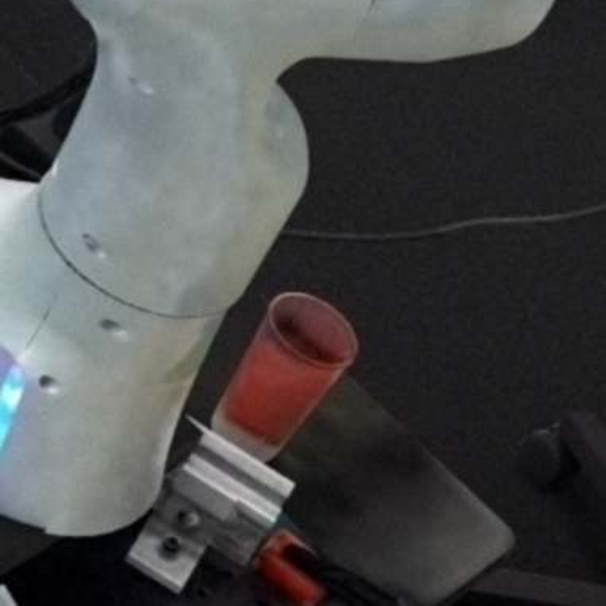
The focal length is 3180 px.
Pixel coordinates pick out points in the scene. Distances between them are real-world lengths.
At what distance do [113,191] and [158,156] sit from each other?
0.036 metres

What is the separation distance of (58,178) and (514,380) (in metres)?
1.791

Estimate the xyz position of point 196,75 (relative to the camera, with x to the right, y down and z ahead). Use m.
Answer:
(-0.046, -0.099, 1.378)

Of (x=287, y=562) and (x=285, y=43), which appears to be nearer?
(x=285, y=43)

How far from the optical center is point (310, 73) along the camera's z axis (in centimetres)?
348.1

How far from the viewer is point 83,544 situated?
1648 millimetres

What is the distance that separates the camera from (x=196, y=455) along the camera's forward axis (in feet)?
5.502

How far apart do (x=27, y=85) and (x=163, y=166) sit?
50.9 centimetres

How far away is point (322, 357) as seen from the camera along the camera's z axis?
1.767m

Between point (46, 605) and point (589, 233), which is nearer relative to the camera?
point (46, 605)

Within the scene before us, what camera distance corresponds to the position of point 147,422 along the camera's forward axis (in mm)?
1545

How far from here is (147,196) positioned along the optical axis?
1.448 meters

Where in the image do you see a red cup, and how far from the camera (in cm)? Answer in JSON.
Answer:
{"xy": [272, 369], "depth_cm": 172.8}

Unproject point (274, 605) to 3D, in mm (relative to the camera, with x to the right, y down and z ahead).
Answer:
(-15, 160, 1683)

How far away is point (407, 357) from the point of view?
10.488ft

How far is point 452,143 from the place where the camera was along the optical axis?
3.506 metres

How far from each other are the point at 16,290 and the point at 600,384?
6.079 ft

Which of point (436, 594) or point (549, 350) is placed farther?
point (549, 350)
